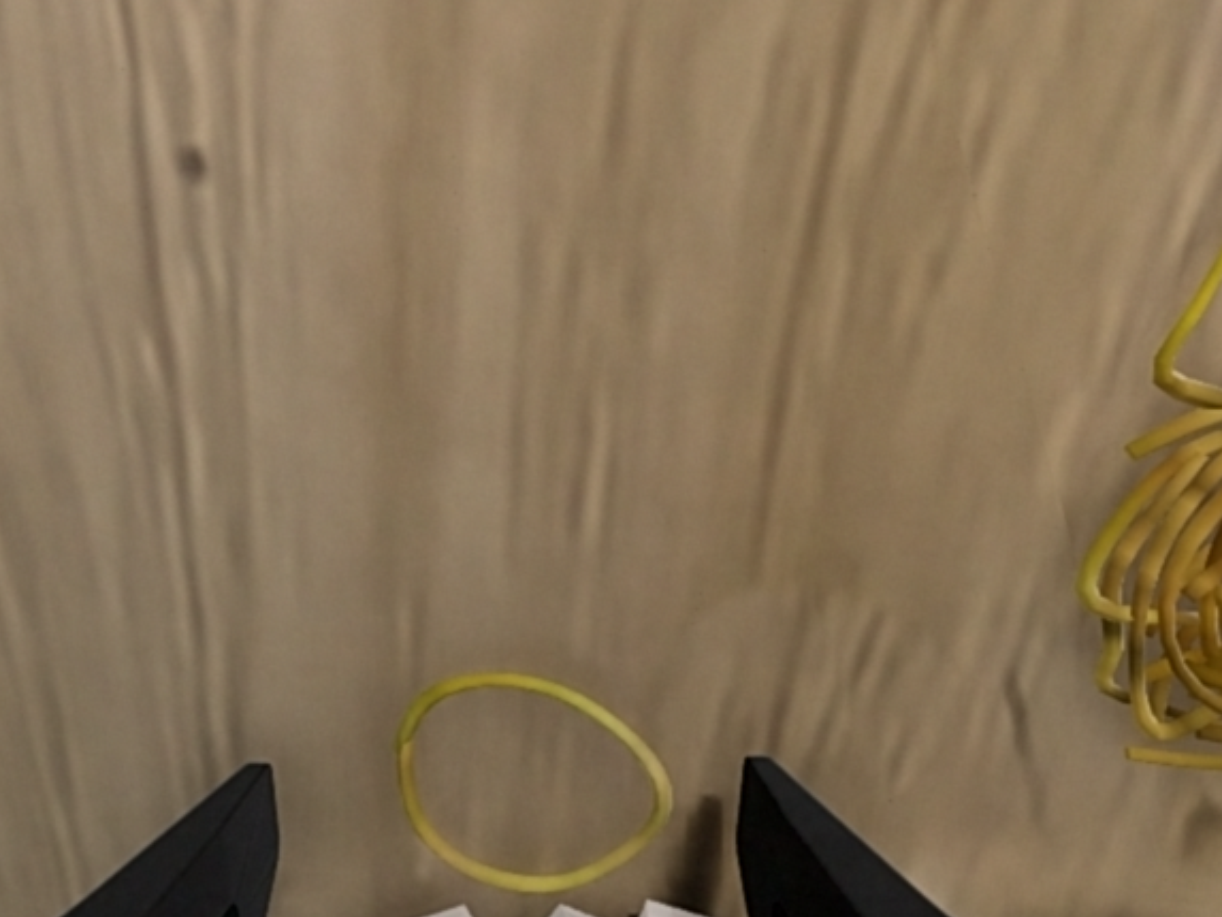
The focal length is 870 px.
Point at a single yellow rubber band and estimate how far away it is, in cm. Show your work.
Position in the image: (645, 760)
Opposite edges: (400, 722), (646, 845)
Size in pixels = √((646 - 400)² + (845 - 722)²) = 275 px
Physical size ≈ 3.7 cm
Distance = focal length × physical size / size in pixels = 870 × 3.7 / 275 = 11.7 cm
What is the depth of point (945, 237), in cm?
9.1
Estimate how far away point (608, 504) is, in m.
0.101
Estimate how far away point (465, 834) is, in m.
0.117
